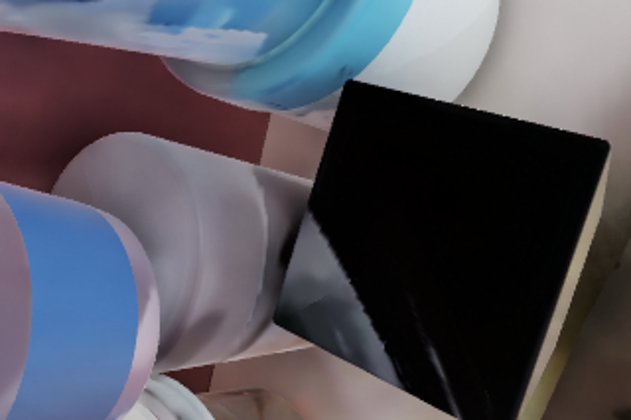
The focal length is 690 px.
Edge to edge, the black glossy box at [407, 247] spans 6.6 cm.
